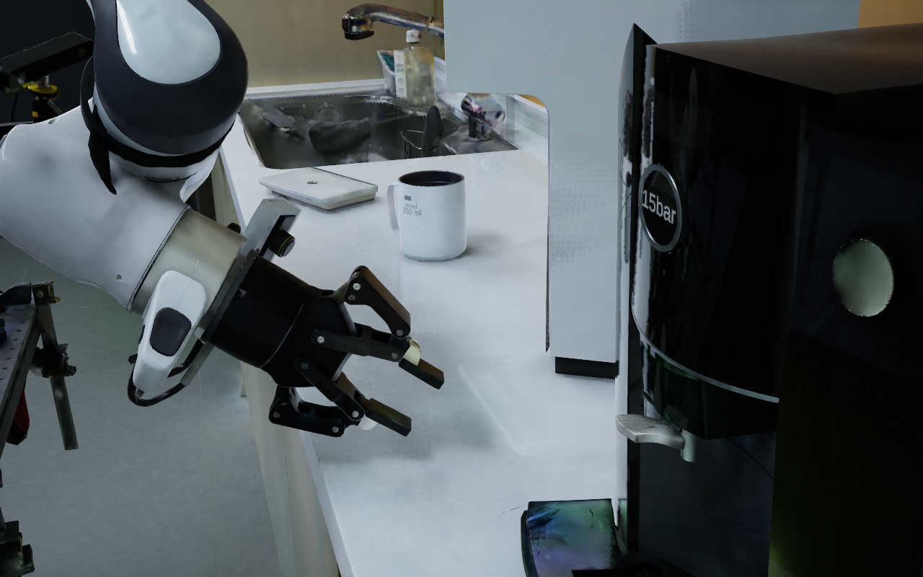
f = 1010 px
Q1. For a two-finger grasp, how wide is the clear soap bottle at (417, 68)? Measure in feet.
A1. 0.3

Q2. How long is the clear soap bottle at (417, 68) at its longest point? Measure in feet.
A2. 0.4

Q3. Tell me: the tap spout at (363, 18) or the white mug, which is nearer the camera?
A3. white mug

